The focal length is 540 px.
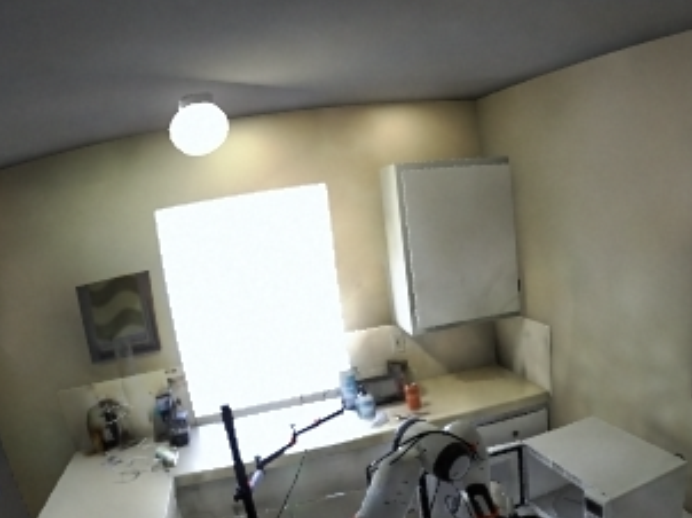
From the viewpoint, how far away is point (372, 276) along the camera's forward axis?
2873 millimetres

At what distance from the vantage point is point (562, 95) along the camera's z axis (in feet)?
6.976

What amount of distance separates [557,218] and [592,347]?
60.0cm

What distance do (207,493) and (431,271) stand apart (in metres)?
1.500

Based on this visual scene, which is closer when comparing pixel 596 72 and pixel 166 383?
pixel 596 72

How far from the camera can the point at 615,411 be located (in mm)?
2003

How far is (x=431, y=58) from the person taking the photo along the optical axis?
6.247 ft

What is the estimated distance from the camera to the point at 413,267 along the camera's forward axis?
258.4 centimetres

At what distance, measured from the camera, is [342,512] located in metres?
2.361

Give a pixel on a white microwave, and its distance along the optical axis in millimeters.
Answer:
(633,514), 1363 millimeters

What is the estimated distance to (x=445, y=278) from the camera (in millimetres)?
2619

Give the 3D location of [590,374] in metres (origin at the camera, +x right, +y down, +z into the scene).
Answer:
(1.075, 0.499, 2.165)

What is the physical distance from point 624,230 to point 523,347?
1.043 meters

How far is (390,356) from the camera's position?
114.91 inches

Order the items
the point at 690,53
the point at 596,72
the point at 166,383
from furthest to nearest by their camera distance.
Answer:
the point at 166,383, the point at 596,72, the point at 690,53

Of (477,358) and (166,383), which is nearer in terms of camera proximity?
(166,383)

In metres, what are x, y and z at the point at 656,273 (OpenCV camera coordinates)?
(1.106, 0.024, 1.708)

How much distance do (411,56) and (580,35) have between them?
0.595m
